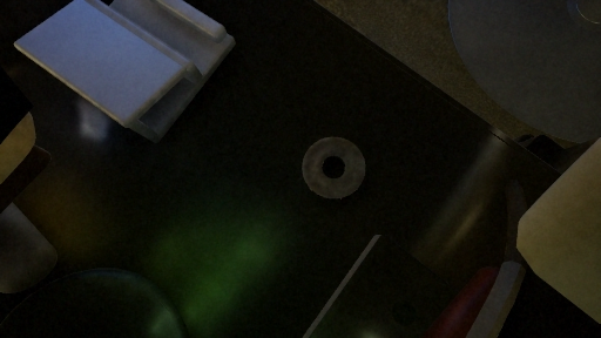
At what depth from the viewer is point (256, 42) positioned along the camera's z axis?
0.12 meters

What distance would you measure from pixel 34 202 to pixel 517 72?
3.327ft

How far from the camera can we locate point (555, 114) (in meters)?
0.85

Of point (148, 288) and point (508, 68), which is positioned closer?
point (148, 288)

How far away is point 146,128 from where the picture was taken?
3.97 inches

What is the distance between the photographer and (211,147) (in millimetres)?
112

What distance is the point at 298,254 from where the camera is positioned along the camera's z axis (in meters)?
0.10

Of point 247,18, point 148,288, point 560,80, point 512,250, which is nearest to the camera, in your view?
point 512,250

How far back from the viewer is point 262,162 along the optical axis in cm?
11.0

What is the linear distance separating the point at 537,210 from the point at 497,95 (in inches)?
38.63

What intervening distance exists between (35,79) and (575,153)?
18.5cm

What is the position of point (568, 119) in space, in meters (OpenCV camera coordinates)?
(0.644, -0.120, 0.845)

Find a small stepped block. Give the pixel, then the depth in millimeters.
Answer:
(109, 68), 98 millimeters

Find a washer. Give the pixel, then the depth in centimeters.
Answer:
[343, 144], 10.7 centimeters

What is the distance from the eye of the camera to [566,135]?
0.84 meters

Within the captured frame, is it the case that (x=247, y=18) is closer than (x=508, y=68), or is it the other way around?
(x=247, y=18)

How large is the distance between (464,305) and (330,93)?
7.0cm

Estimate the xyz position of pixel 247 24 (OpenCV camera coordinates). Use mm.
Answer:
(-18, -49, 119)

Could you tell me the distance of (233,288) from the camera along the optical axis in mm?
103
